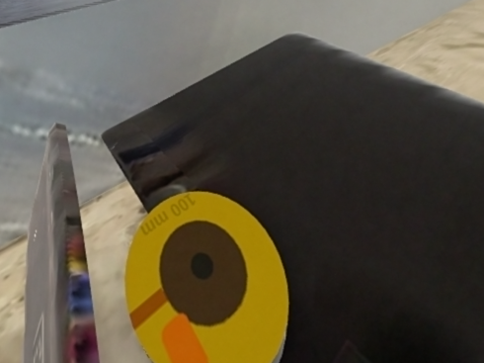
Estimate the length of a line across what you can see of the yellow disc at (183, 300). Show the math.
Physical size ≈ 5.4 cm
Opposite edges: (126, 300), (288, 300)
Size in pixels = 288 − 126 = 162 px
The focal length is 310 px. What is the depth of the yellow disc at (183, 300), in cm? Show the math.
Distance from the camera = focal length × physical size / size in pixels = 310 × 5.4 / 162 = 10.3 cm
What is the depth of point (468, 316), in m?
0.107
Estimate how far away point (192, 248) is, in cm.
11.7
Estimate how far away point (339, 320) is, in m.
0.109
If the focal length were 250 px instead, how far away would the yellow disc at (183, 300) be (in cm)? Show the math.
Distance from the camera = focal length × physical size / size in pixels = 250 × 5.4 / 162 = 8.3 cm
